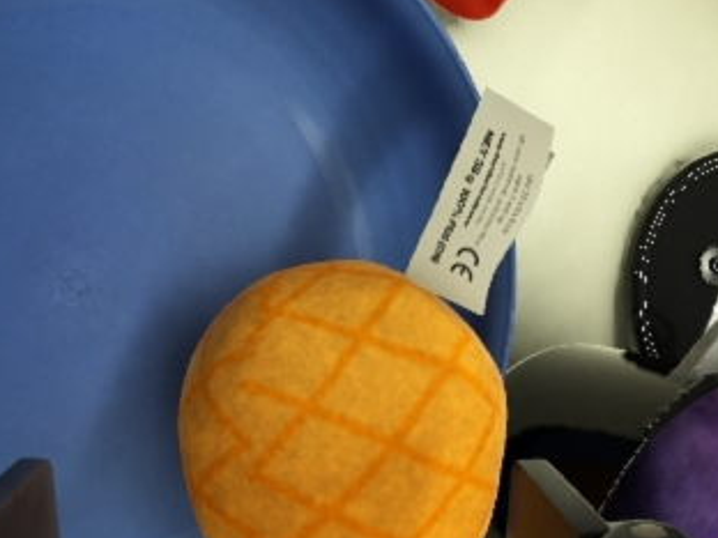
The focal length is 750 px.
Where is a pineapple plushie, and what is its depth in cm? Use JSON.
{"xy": [392, 396], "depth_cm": 15.7}
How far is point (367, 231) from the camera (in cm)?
23.1
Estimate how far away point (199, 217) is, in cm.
21.5
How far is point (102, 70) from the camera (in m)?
0.20
